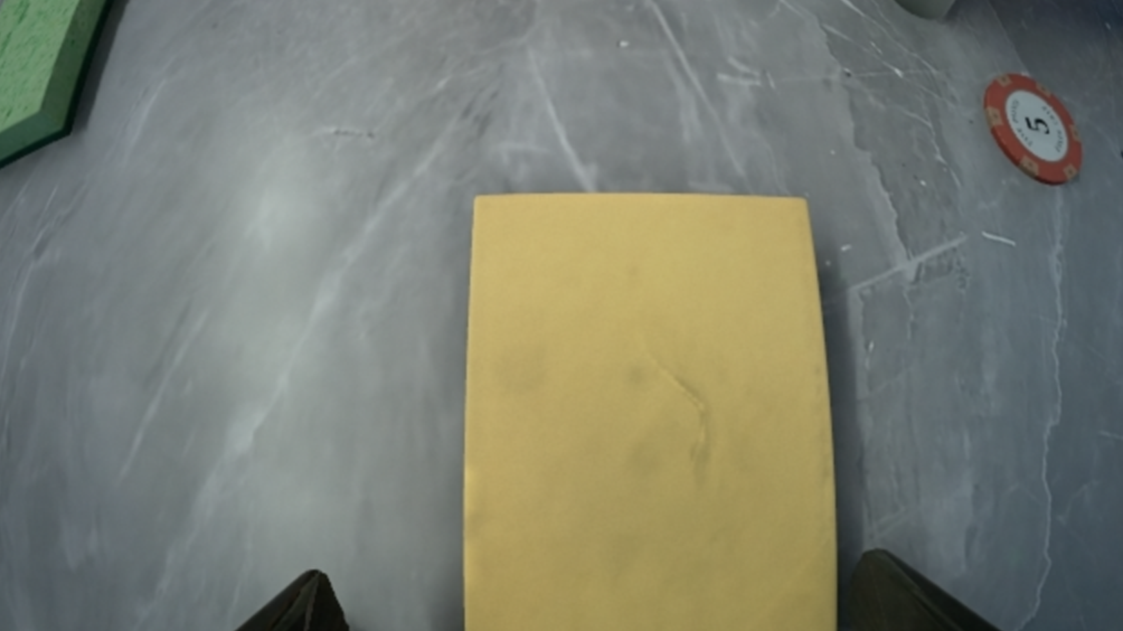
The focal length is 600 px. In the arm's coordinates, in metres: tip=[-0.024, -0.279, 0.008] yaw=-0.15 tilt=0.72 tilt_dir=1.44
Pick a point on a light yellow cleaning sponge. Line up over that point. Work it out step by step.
Light yellow cleaning sponge: at (700, 344)
Where the gripper would land: (596, 600)
Error right in the picture ~ 0.021 m
Error up in the picture ~ 0.046 m
Picture right, in the arm's axes = (cos(yaw), sin(yaw)) = (cos(-0.15), sin(-0.15)) = (0.989, -0.149)
Picture up, in the arm's axes = (-sin(yaw), cos(yaw)) = (0.149, 0.989)
Move = error right * picture right + error up * picture up = 0.021 * (0.989, -0.149) + 0.046 * (0.149, 0.989) = (0.028, 0.042) m
New position = tip + move = (-0.024, -0.279) + (0.028, 0.042) = (0.004, -0.237) m
Length of the move = sqrt(0.028**2 + 0.042**2) = 0.050 m
Already lined up (within 0.02 m)? 0.050 >= 0.02, so no
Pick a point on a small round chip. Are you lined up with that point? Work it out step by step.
Small round chip: at (1058, 152)
Where the gripper would land: (596, 600)
Error right in the picture ~ 0.148 m
Error up in the picture ~ 0.103 m
Picture right, in the arm's axes = (cos(yaw), sin(yaw)) = (cos(-0.15), sin(-0.15)) = (0.989, -0.149)
Picture up, in the arm's axes = (-sin(yaw), cos(yaw)) = (0.149, 0.989)
Move = error right * picture right + error up * picture up = 0.148 * (0.989, -0.149) + 0.103 * (0.149, 0.989) = (0.162, 0.080) m
New position = tip + move = (-0.024, -0.279) + (0.162, 0.080) = (0.138, -0.199) m
Length of the move = sqrt(0.162**2 + 0.080**2) = 0.181 m
Lined up (within 0.02 m)? 0.181 >= 0.02, so no
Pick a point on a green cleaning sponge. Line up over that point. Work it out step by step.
Green cleaning sponge: at (26, 44)
Where the gripper would land: (596, 600)
Error right in the picture ~ -0.217 m
Error up in the picture ~ 0.170 m
Picture right, in the arm's axes = (cos(yaw), sin(yaw)) = (cos(-0.15), sin(-0.15)) = (0.989, -0.149)
Picture up, in the arm's axes = (-sin(yaw), cos(yaw)) = (0.149, 0.989)
Move = error right * picture right + error up * picture up = -0.217 * (0.989, -0.149) + 0.170 * (0.149, 0.989) = (-0.189, 0.200) m
New position = tip + move = (-0.024, -0.279) + (-0.189, 0.200) = (-0.213, -0.079) m
Length of the move = sqrt((-0.189)**2 + 0.200**2) = 0.275 m
Already lined up (within 0.02 m)? 0.275 >= 0.02, so no
